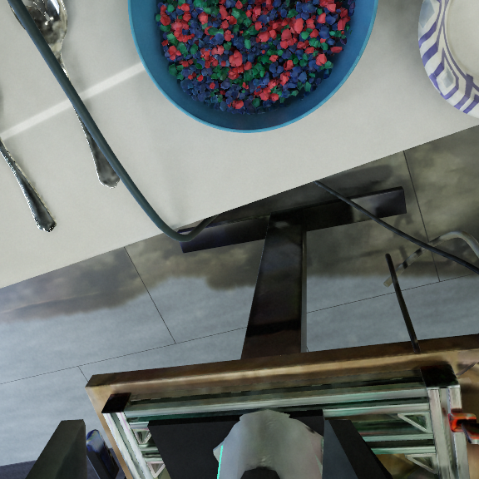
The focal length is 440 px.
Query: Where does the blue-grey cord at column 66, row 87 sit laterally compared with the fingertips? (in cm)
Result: Left: 10.8 cm.
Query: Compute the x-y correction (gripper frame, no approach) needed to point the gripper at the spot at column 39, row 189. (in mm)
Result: Left: 184 mm, up: 65 mm.
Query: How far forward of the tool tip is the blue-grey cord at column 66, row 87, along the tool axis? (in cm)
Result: 23.7 cm.
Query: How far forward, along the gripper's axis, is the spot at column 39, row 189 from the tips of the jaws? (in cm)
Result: 37.0 cm.
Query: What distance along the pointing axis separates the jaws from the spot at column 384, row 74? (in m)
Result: 0.267 m.
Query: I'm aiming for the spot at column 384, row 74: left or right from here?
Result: Right.
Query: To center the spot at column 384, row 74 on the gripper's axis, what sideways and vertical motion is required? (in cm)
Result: Right: 14.9 cm, up: 16.2 cm.
